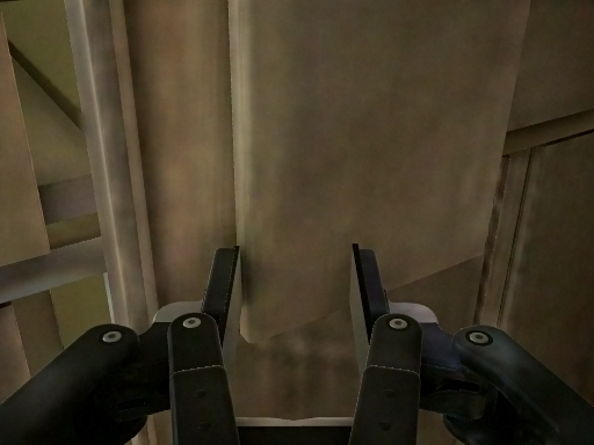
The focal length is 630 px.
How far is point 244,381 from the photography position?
1.191 feet

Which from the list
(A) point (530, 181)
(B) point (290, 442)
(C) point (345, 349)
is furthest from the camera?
(A) point (530, 181)

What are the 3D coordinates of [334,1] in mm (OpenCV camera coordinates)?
(10, -60, 169)

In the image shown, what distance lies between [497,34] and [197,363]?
0.148m

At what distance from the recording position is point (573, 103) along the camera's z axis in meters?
0.413

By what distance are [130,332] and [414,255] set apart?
12.2cm

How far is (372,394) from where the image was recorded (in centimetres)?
12.3

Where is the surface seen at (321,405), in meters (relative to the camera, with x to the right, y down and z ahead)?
(0.016, 0.120, 0.412)

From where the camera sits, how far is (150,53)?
0.531ft

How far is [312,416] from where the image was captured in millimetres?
412

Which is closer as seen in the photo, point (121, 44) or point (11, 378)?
point (121, 44)

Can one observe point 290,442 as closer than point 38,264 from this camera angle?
Yes

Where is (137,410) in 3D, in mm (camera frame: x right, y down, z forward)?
(-38, 45, 150)

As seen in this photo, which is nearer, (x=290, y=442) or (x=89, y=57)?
(x=290, y=442)

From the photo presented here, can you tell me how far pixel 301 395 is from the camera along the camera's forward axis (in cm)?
39.7

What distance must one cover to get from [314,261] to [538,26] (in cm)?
24.0

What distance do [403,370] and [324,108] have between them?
0.275ft

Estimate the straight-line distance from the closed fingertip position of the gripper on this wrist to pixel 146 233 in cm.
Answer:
4.8

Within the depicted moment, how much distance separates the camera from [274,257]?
0.646 ft

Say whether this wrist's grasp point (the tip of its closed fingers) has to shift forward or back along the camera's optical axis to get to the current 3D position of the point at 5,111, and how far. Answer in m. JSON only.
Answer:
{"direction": "forward", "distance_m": 0.025}

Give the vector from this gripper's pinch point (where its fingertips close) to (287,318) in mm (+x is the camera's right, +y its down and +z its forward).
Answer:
(-3, 16, 14)

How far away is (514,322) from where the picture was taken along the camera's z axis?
1.661 ft

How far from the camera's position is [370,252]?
0.618 ft

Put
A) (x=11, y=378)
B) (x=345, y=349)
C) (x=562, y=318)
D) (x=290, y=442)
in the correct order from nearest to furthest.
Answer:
1. (x=290, y=442)
2. (x=11, y=378)
3. (x=345, y=349)
4. (x=562, y=318)

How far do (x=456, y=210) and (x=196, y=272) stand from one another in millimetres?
102

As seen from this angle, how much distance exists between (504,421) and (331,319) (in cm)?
23.6

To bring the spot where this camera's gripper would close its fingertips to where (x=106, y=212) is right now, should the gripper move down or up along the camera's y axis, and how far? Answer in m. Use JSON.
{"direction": "up", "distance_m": 0.019}
